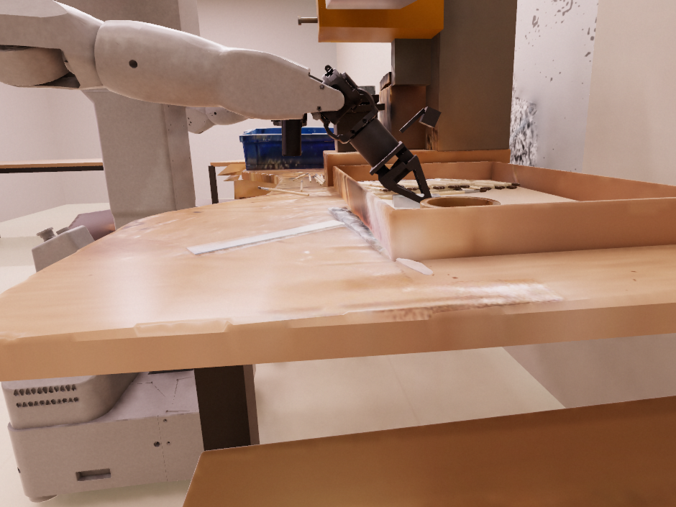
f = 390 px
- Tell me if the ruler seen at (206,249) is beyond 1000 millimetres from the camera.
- no
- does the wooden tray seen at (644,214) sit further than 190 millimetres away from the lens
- yes
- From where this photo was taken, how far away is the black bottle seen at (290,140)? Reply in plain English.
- Measured from the camera, the black bottle seen at (290,140) is 999 millimetres away.
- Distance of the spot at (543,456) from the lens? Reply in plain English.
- The distance between the lens and the spot at (543,456) is 236 millimetres.
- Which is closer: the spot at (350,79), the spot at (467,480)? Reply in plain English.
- Comparing how far the spot at (350,79) and the spot at (467,480) are from the camera, the nearer is the spot at (467,480).
